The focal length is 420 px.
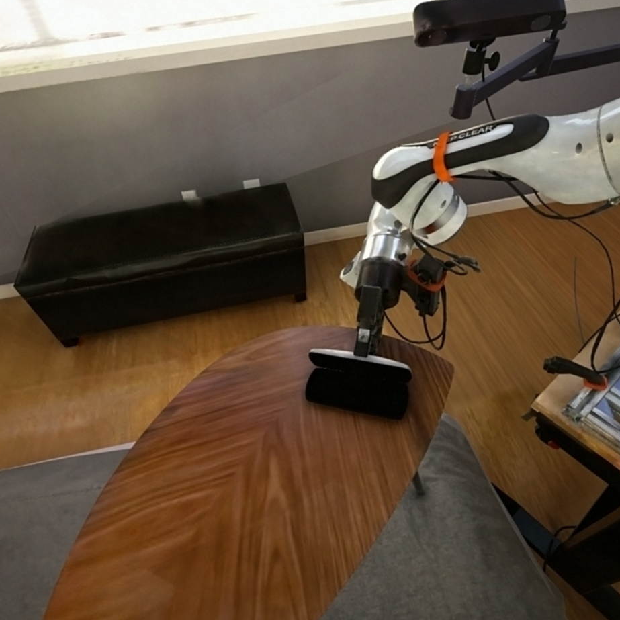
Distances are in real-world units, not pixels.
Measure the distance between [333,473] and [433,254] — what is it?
197.5 centimetres

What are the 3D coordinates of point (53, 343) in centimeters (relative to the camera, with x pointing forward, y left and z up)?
(204.3, 126.6, -16.6)

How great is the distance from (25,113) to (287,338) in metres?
1.63

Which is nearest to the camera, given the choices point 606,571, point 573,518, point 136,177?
point 606,571

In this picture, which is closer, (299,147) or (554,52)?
(554,52)

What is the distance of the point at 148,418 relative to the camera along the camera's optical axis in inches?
68.99

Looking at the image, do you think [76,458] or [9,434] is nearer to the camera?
[76,458]

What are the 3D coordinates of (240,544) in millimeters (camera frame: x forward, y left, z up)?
(539, 89, -302)

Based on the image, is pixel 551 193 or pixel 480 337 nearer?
pixel 551 193

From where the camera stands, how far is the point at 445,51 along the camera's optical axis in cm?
184.8

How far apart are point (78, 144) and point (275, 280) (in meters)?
1.03

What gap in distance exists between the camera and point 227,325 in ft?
6.82

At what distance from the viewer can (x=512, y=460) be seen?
5.206 feet

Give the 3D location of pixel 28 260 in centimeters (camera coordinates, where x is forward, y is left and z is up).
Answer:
(179.8, 122.4, 21.5)

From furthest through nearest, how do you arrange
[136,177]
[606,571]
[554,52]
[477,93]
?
[136,177] → [606,571] → [554,52] → [477,93]

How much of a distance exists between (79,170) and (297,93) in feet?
3.39

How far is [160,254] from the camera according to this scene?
5.806 feet

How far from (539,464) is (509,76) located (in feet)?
4.65

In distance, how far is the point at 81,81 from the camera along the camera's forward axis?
1617 millimetres

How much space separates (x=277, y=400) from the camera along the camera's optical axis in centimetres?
68.1

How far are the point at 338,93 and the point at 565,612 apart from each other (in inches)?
81.41

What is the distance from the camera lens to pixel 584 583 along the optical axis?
3.730 ft

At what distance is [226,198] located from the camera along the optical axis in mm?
2029
